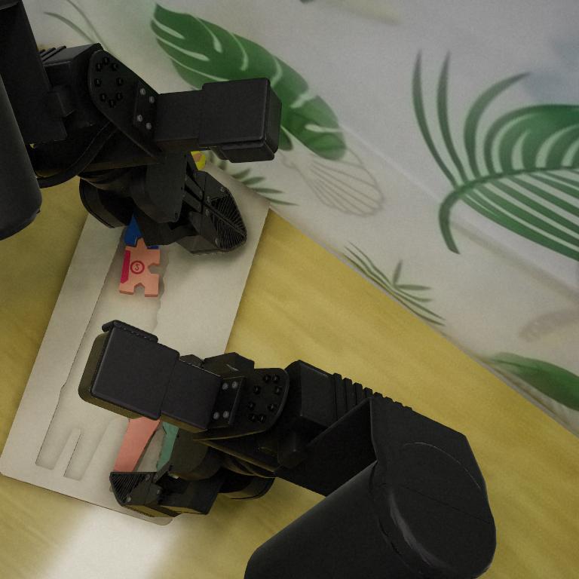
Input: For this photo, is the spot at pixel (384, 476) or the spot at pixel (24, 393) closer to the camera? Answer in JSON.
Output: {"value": "spot at pixel (384, 476)"}
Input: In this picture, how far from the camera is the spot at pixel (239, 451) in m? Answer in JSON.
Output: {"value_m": 0.756}
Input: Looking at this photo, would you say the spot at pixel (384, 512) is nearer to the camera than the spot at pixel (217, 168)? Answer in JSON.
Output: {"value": true}
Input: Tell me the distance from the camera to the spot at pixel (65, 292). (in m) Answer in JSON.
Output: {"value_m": 0.967}
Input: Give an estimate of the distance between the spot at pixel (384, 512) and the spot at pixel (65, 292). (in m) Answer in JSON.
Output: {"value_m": 0.439}
